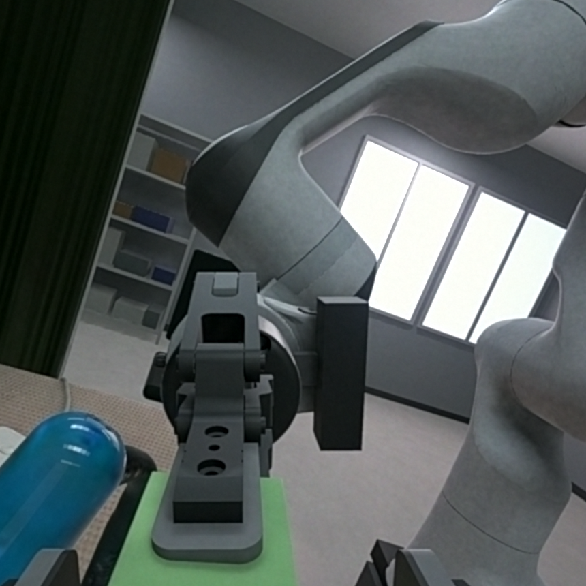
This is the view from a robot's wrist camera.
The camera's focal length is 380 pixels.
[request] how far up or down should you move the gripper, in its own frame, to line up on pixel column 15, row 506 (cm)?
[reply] 3.8 cm down
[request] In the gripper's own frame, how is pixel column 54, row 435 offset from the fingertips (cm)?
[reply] 9.0 cm left; 1.4 cm down; 9.4 cm forward
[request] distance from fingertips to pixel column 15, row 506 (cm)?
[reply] roughly 13.0 cm
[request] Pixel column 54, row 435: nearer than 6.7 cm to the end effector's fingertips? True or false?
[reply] false
